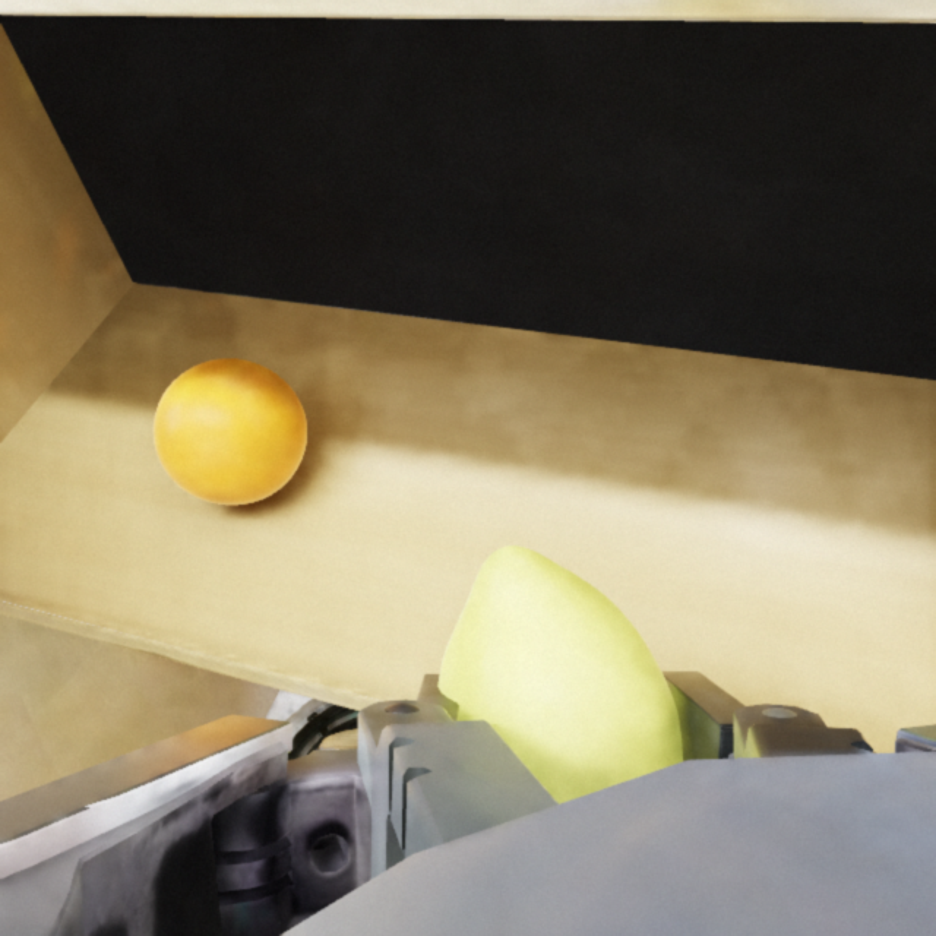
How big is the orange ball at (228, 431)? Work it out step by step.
Physical size ≈ 4.0 cm
Edge pixels: (153, 431), (306, 431)
Size in pixels = 306 - 153 = 153 px
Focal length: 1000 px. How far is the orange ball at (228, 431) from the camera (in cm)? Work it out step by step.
Depth = focal length · physical size / size in pixels = 1000 · 4.0 / 153 = 26.1 cm
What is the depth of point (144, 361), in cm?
34.1
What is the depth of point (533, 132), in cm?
26.4
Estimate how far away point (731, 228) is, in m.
0.265
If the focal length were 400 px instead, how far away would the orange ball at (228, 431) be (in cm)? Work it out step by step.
Depth = focal length · physical size / size in pixels = 400 · 4.0 / 153 = 10.5 cm
